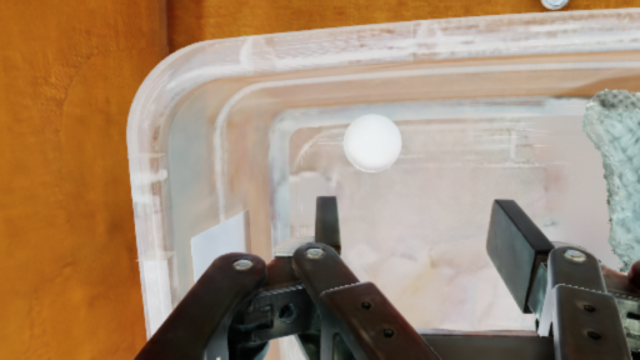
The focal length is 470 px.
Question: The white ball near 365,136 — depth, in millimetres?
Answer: 276

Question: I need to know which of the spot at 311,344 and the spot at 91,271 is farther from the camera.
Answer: spot at 91,271

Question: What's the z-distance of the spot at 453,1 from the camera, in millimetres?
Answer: 294

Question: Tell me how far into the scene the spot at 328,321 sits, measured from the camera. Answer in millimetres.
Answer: 101

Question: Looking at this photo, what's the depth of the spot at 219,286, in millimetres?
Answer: 108

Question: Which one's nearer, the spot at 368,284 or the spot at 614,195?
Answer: spot at 368,284

